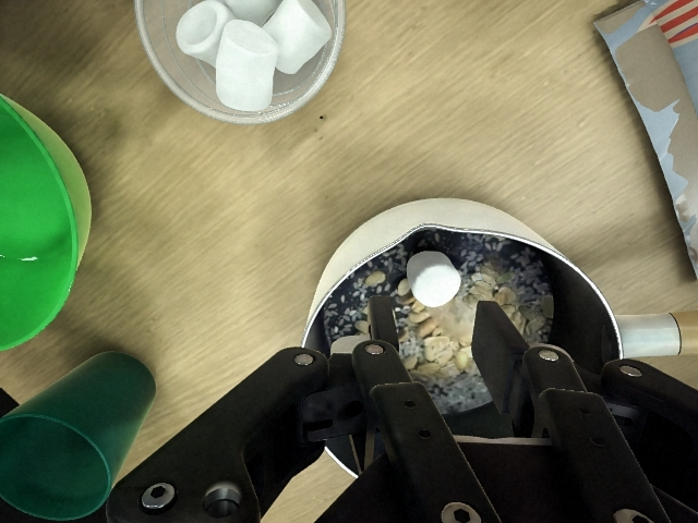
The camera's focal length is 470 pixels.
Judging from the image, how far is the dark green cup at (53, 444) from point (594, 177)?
382 mm
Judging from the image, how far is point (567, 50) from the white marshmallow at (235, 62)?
179 mm
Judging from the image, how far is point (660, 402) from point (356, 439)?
72 mm
